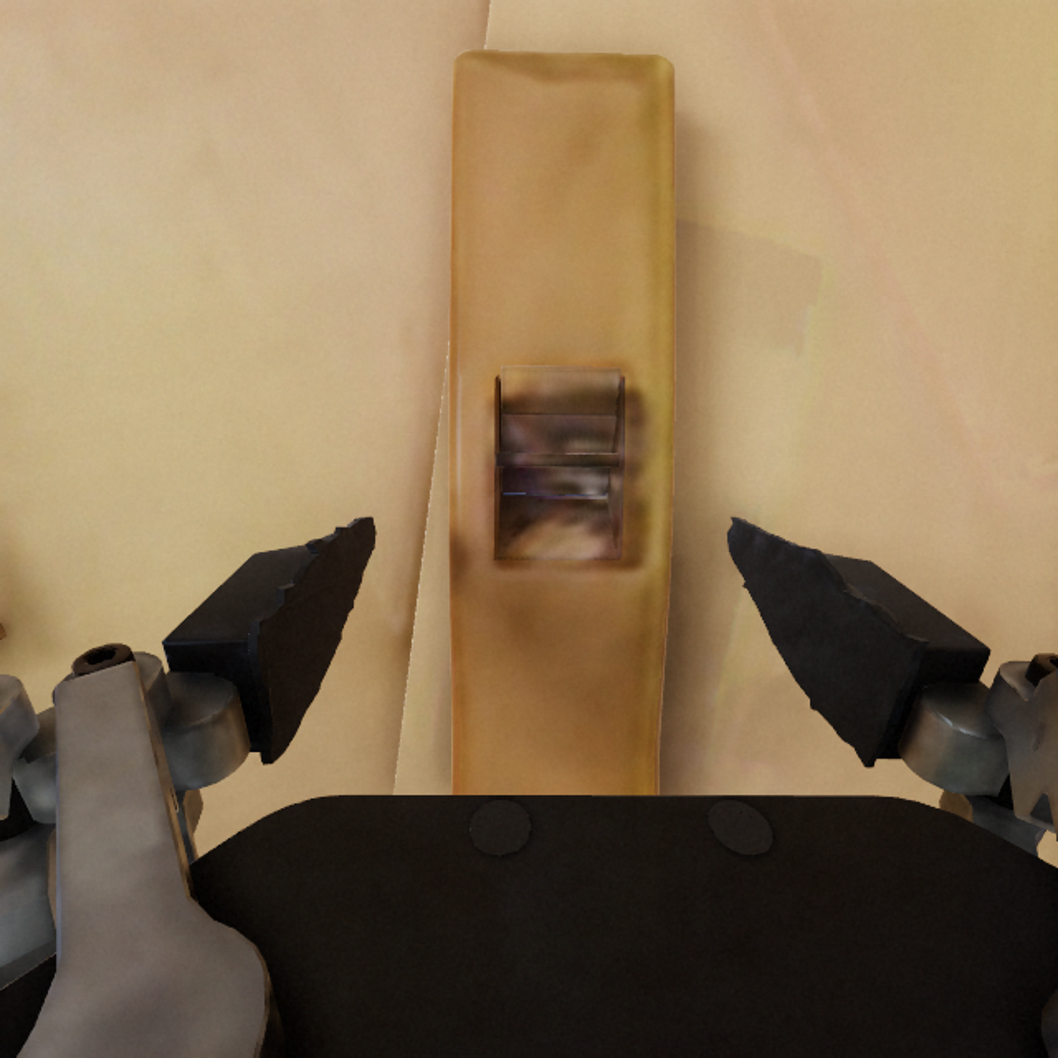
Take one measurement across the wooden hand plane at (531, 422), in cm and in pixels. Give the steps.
Actual size: about 5.5 cm
Edge pixels: (448, 422), (674, 422)
Size in pixels = 674 - 448 = 226 px
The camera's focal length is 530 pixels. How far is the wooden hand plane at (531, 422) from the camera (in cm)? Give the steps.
Depth = focal length * actual size / size in pixels = 530 * 5.5 / 226 = 12.9 cm
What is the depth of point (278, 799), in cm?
17.7
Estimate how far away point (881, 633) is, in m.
0.073
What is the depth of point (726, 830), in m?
0.043
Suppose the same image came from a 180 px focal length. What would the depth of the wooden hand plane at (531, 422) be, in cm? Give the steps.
Depth = focal length * actual size / size in pixels = 180 * 5.5 / 226 = 4.4 cm
